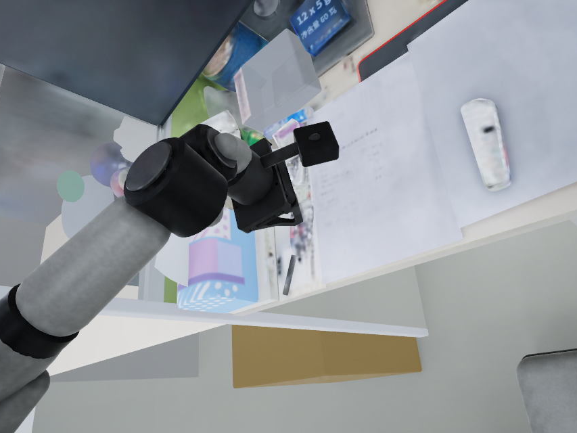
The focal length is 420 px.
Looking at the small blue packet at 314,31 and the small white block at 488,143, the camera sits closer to the small white block.
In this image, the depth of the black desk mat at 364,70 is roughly 0.671 m.
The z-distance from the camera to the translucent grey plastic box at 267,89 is 0.773 m.
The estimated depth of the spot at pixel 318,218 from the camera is 0.665 m.
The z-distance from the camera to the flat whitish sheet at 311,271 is 0.653 m.
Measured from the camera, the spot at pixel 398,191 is 0.568 m away.
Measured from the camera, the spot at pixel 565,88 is 0.444 m away.
